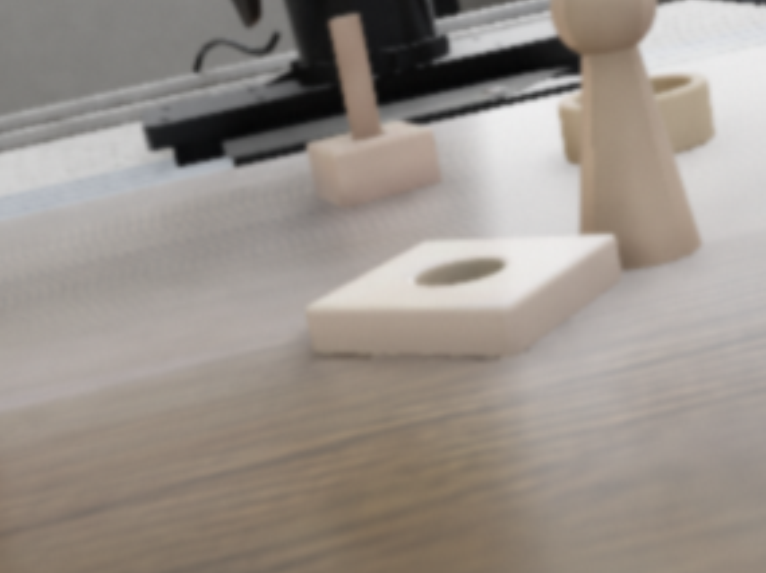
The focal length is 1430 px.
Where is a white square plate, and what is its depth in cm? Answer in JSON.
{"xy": [514, 289], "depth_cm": 25.3}
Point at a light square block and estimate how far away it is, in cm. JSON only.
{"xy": [409, 151], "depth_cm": 39.9}
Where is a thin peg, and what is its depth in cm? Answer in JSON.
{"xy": [358, 90], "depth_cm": 40.1}
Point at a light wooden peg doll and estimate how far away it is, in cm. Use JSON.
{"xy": [622, 189], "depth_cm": 28.0}
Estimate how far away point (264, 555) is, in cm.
19.1
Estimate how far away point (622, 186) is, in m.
0.280
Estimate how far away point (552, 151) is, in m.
0.413
